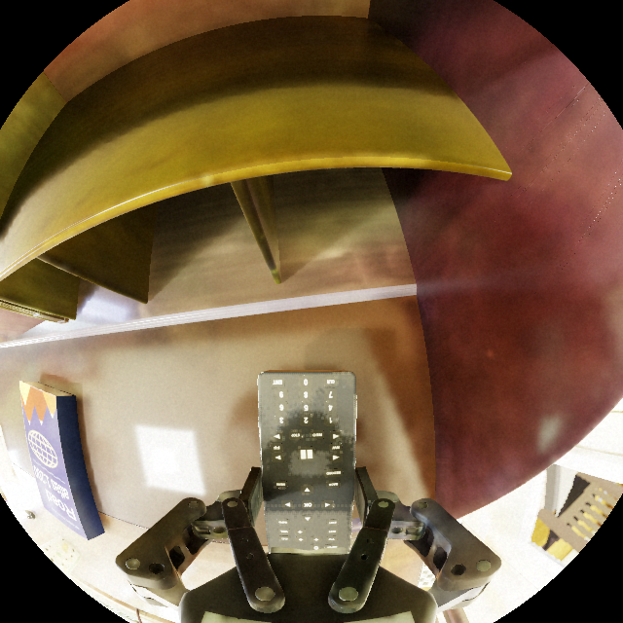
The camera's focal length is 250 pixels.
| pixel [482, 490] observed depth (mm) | 103 |
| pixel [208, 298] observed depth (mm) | 196 |
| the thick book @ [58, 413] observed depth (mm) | 151 |
